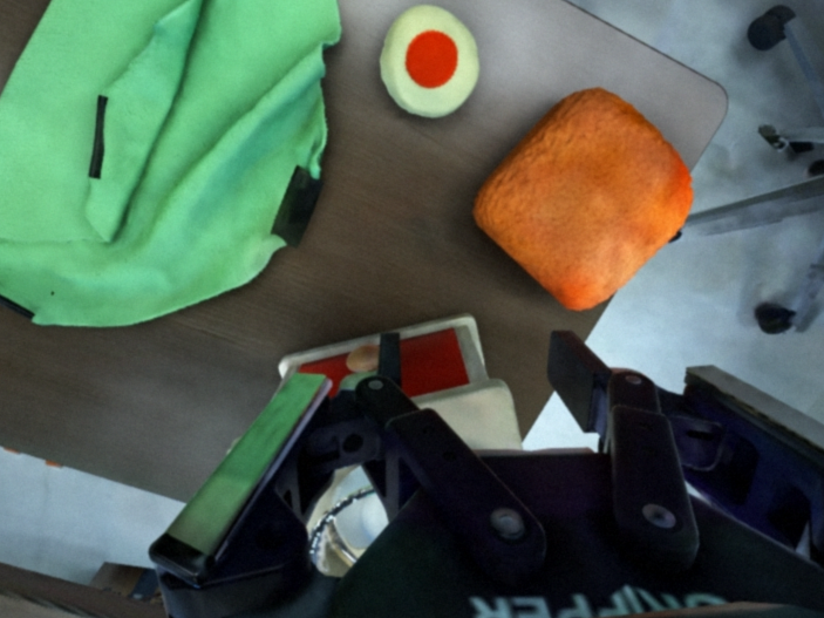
| breadth of the yellow plush | 0.056 meters |
| the yellow plush at pixel (438, 72) to the green cloth at pixel (107, 188) dist | 0.212 meters |
